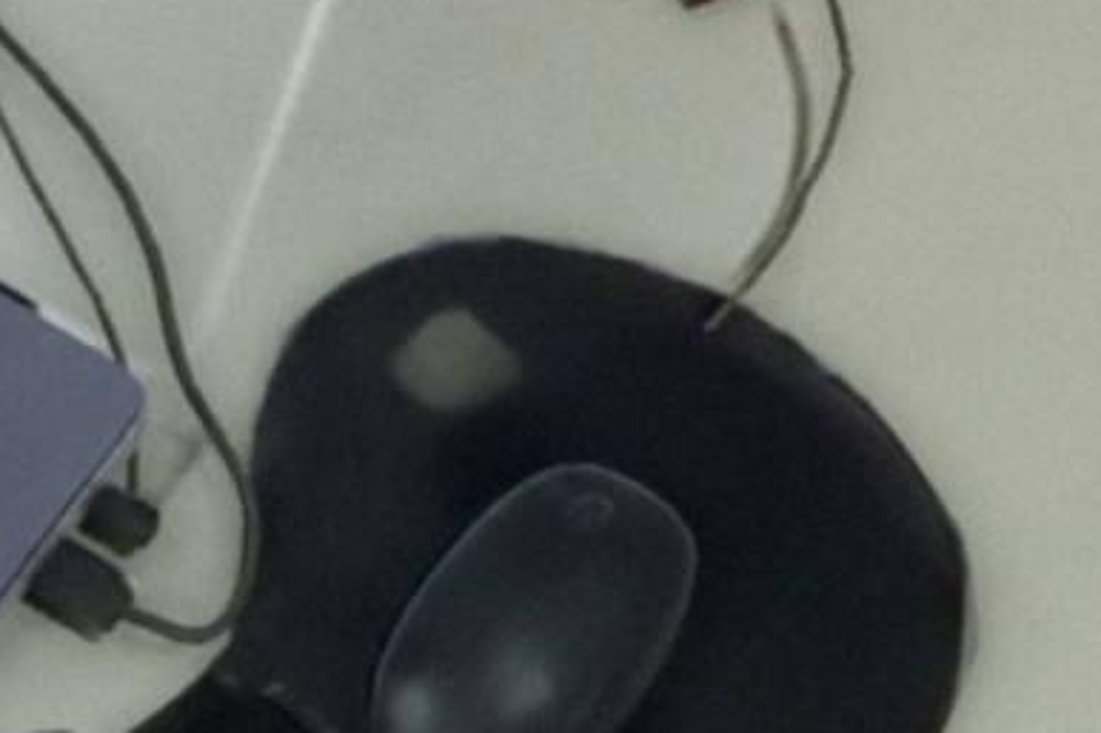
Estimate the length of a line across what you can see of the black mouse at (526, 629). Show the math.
Physical size ≈ 5.6 cm
Edges: (436, 569), (635, 701)
Apparent size = √((635 - 436)² + (701 - 569)²) = 239 px
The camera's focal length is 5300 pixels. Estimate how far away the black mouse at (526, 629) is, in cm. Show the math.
Depth = focal length · physical size / apparent size = 5300 · 5.6 / 239 = 124.2 cm
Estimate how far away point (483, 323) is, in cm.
128.0
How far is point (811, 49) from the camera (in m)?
1.327
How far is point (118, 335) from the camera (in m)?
1.288
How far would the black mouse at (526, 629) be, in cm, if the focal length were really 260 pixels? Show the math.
Depth = focal length · physical size / apparent size = 260 · 5.6 / 239 = 6.1 cm
